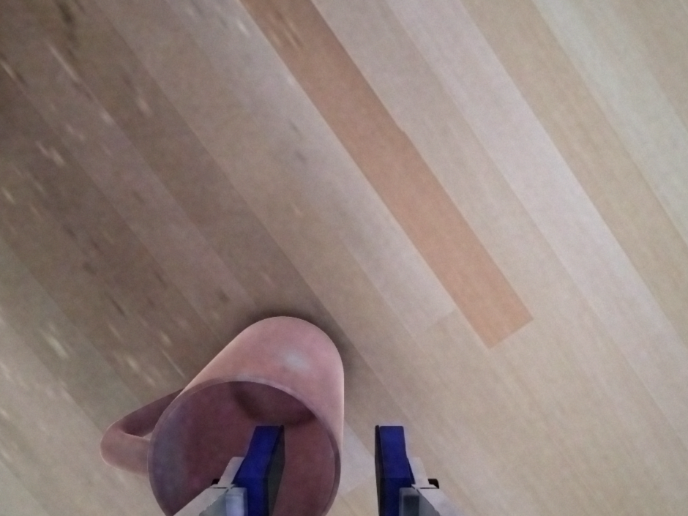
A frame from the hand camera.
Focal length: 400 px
**Question:** Need the closer of point <151, 417> and point <146, 468> to the camera. Tell me briefly.
**Answer:** The closer one is point <146, 468>.

**Question:** Which is farther out, point <227, 502> or point <171, 471>? Tell me briefly.
**Answer:** That would be point <171, 471>.

**Question:** How much depth separates point <267, 465> from point <303, 360>? Tell me briefly.
**Answer:** Point <303, 360> is 43 millimeters farther back.

**Question:** What is the distance between the camera and point <243, 339>? Tell me briefly.
**Answer:** Close to 210 millimeters.

**Question:** Can you estimate how far point <146, 468> is from point <243, 339>? Tell me briefly.
**Answer:** The distance is about 68 millimeters.

**Question:** What distance is there between point <303, 360> and point <171, 471>? Tell me briefly.
**Answer:** That's roughly 74 millimeters.

**Question:** What is the Euclidean distance between point <151, 417> and point <227, 502>? Tell me briefly.
**Answer:** Around 95 millimeters.

